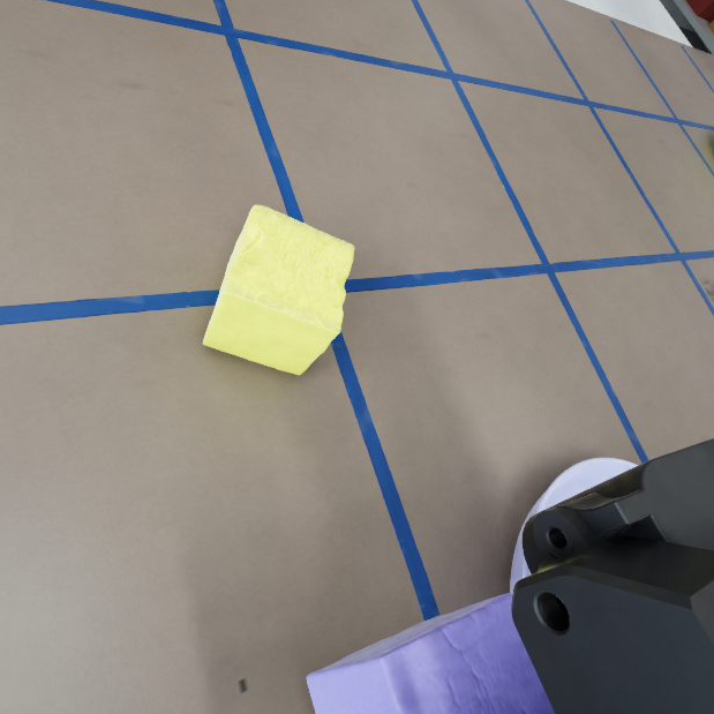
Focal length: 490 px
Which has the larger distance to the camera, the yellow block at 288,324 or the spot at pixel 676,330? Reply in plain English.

Seen from the camera, of the yellow block at 288,324 and the spot at pixel 676,330 the further one is the spot at pixel 676,330.

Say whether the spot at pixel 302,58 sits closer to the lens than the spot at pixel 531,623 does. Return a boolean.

False

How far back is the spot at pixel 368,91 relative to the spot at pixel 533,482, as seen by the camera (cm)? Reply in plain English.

The spot at pixel 368,91 is farther from the camera than the spot at pixel 533,482 by 10.1 centimeters.

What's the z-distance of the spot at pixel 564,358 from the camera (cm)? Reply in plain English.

Relative to the camera, the spot at pixel 564,358 sits at a depth of 40.9 centimeters.

